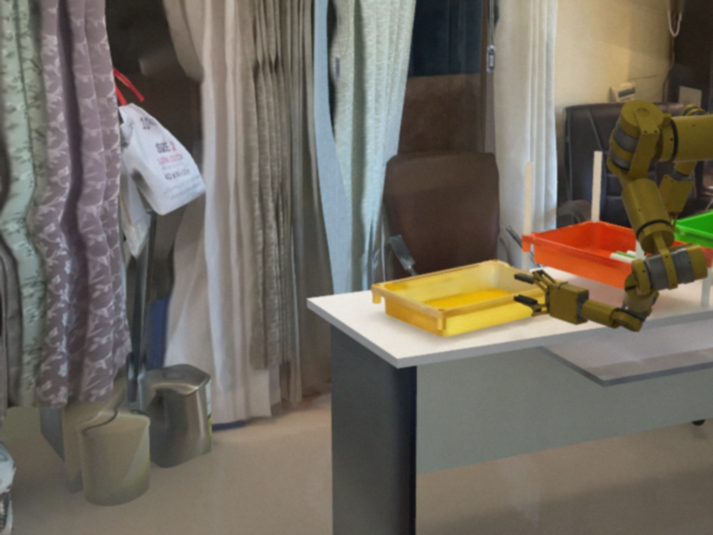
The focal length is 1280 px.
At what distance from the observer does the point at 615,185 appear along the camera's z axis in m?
4.879

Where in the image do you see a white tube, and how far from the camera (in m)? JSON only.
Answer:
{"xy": [598, 163], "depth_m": 3.713}

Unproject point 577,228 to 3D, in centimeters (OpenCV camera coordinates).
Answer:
(64.4, -11.2, 372.5)

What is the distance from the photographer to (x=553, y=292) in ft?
10.239

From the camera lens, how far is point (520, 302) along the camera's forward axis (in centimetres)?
324.3

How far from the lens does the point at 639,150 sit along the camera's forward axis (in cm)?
280.0

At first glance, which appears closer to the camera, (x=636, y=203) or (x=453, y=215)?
(x=636, y=203)

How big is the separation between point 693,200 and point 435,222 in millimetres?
1047

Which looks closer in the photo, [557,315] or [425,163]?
[557,315]

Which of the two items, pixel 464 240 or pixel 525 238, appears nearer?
pixel 525 238

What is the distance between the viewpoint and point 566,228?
3.723m

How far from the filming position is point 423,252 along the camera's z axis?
4.651m

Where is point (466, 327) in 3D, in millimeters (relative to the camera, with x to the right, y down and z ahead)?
(280, 152, 3258)

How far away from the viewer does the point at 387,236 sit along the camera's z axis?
4.615 metres

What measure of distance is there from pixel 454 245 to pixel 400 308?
1368 millimetres

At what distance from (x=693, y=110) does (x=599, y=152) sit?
0.375 meters

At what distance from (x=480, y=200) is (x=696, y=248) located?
202.4cm

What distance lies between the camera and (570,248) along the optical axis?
3470 millimetres
